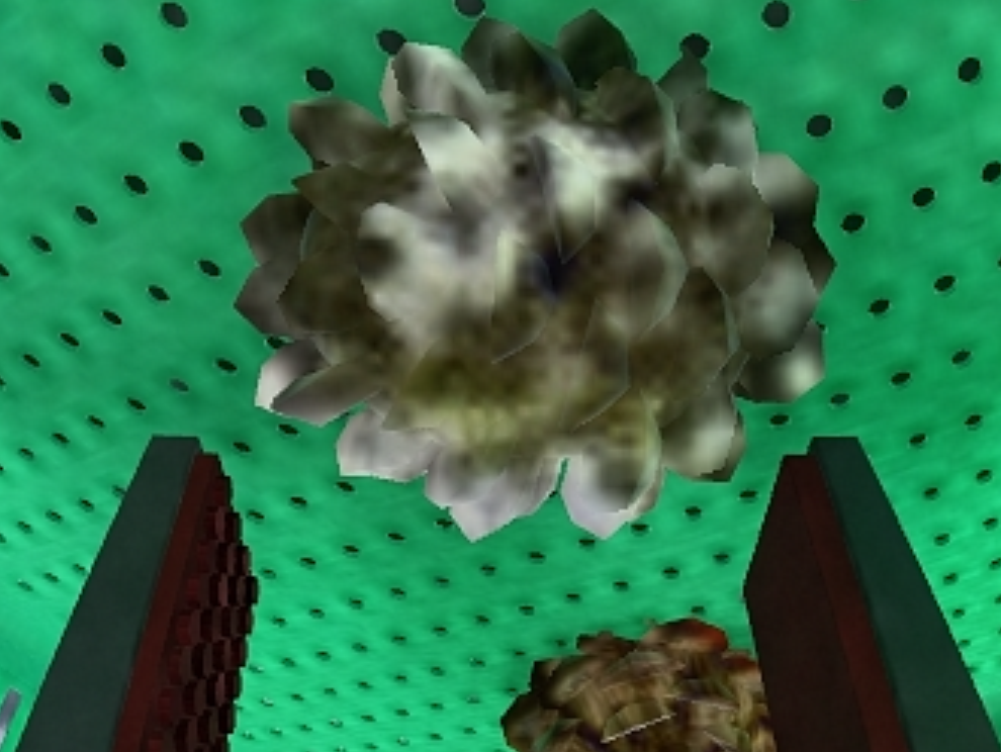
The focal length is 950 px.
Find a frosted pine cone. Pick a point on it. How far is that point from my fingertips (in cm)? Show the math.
Where the fingertips would meet: at (505, 518), depth ≈ 9.4 cm
Frosted pine cone: at (684, 244), depth ≈ 6.3 cm
Ahead = object depth − fingertip depth = 6.3 − 9.4 = -3.1 cm
Right of the fingertips ≈ 1.1 cm
Down from the fingertips ≈ -2.4 cm
Distance = √(ahead² + right² + down²) = √((-3.1)² + 1.1² + (-2.4)²) = 4.1 cm
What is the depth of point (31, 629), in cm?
15.0
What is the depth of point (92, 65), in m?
0.08
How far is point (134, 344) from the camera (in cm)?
10.0
